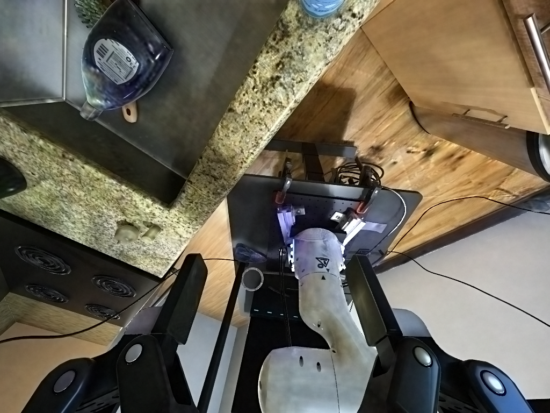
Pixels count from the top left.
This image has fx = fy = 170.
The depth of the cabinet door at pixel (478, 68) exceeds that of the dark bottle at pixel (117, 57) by 9.1 cm.
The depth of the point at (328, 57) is 25.8 cm.
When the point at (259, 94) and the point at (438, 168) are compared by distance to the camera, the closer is the point at (259, 94).
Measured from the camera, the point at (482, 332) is 106.8 cm away.
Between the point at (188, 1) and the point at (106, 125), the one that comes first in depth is the point at (188, 1).
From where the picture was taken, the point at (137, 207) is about 47.3 cm away.
